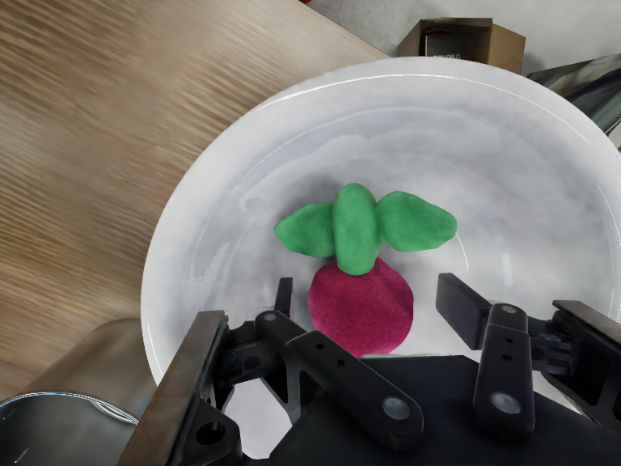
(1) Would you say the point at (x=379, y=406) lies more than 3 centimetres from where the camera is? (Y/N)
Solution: Y
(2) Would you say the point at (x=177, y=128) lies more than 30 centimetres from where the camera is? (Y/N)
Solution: N
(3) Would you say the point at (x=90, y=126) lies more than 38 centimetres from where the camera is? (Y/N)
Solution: N
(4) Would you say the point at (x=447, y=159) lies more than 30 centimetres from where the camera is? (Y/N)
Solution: N
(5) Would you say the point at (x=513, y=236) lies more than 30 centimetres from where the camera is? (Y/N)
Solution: N
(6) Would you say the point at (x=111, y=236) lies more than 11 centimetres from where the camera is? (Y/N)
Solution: Y
